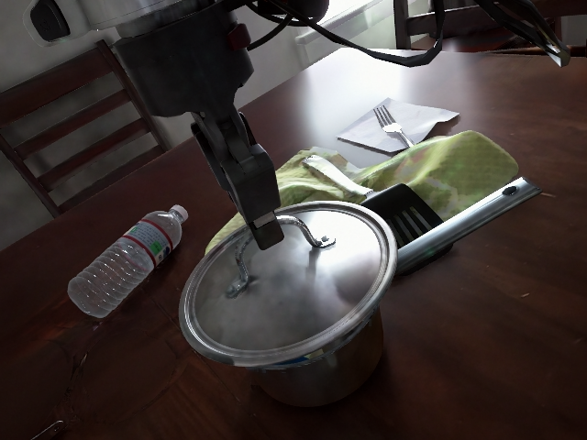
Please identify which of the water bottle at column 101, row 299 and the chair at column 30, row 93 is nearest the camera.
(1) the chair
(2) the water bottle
2

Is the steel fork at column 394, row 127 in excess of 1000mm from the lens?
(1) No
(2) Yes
1

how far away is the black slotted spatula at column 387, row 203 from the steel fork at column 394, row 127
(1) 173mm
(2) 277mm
2

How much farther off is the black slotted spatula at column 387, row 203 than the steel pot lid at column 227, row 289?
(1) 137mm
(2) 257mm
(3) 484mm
1

